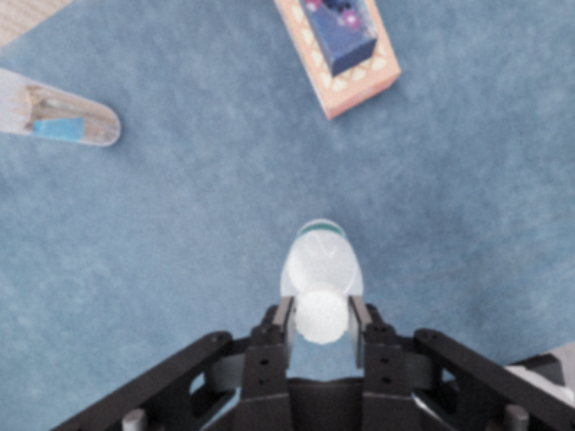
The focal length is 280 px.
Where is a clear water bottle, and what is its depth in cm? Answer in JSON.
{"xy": [308, 263], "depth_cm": 17.3}
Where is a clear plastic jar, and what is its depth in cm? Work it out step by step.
Pixel: (58, 123)
Endpoints: (69, 141), (76, 95)
Apparent span = √((76 - 69)² + (141 - 95)²) = 47 px
Real span ≈ 5.2 cm
Depth = focal length · real span / apparent span = 280 · 5.2 / 47 = 31.0 cm
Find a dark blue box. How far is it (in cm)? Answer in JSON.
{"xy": [338, 45], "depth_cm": 26.7}
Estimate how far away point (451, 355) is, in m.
0.095
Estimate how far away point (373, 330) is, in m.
0.112
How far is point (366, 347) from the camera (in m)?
0.091
